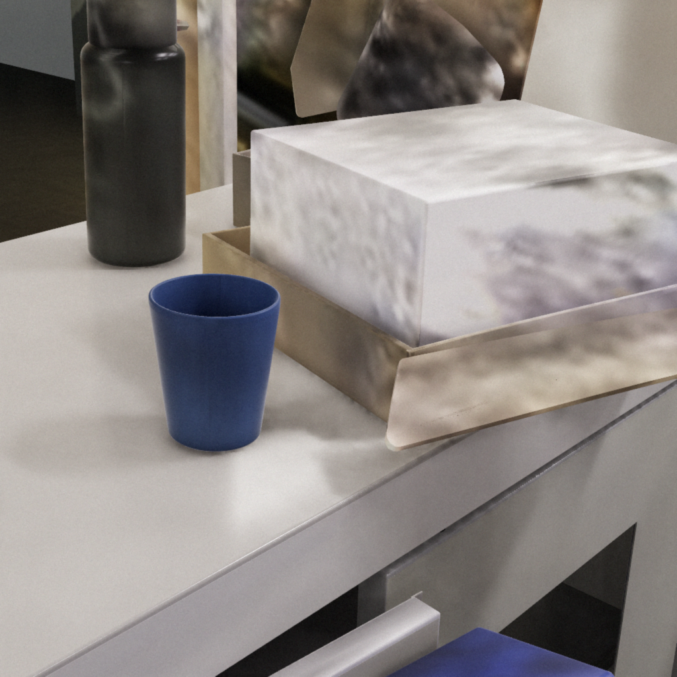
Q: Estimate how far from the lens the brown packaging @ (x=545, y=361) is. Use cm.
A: 66.4 centimeters
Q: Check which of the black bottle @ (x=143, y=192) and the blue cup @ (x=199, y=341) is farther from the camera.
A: The black bottle
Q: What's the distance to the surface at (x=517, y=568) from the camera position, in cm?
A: 77.6 centimeters
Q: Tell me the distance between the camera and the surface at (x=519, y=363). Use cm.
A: 65.8 centimeters
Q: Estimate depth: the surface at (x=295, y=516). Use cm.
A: 58.5 centimeters
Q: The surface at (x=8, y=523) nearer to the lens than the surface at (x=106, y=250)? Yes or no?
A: Yes
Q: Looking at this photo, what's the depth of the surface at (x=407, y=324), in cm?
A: 66.7 centimeters
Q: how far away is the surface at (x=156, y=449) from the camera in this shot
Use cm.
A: 64.4 centimeters
